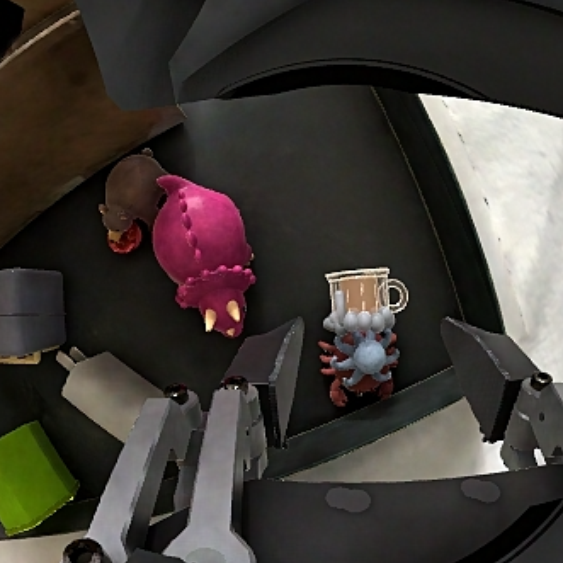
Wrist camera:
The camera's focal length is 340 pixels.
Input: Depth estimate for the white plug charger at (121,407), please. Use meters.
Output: 0.120 m
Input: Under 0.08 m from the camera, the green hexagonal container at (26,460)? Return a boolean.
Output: false
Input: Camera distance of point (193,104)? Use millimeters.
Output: 159 mm
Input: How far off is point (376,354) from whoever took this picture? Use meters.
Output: 0.131 m
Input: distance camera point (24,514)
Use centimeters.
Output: 10.2 cm
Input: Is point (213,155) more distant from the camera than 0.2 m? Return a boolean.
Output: false
